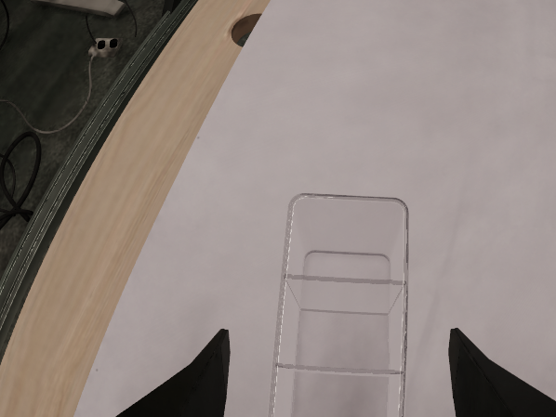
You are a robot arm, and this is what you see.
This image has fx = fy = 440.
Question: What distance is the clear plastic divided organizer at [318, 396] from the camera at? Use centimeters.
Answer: 17.7 centimeters

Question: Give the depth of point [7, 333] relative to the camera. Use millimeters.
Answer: 960 millimeters

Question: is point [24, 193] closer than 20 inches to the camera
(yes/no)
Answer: no

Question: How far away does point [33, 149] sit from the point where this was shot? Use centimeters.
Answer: 116.5 centimeters

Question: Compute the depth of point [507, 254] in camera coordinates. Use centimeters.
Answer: 28.5 centimeters

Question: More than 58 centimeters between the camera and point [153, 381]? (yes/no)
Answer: no

